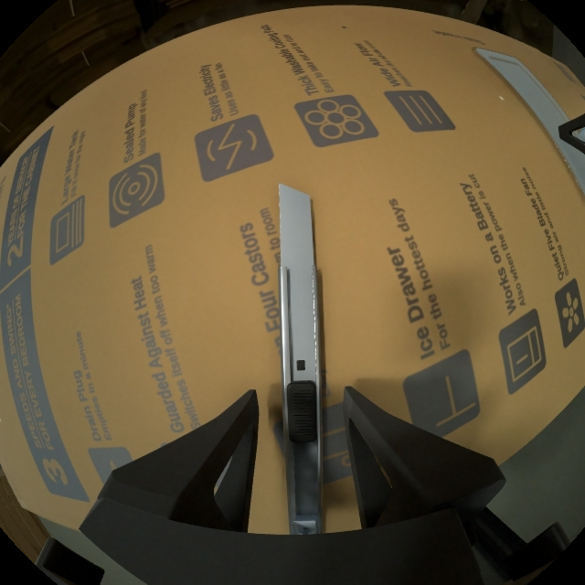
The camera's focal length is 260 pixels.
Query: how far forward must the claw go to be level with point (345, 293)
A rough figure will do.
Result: 0.03 meters
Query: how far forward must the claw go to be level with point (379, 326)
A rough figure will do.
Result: 0.02 meters
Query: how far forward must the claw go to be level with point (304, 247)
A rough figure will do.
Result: 0.04 meters
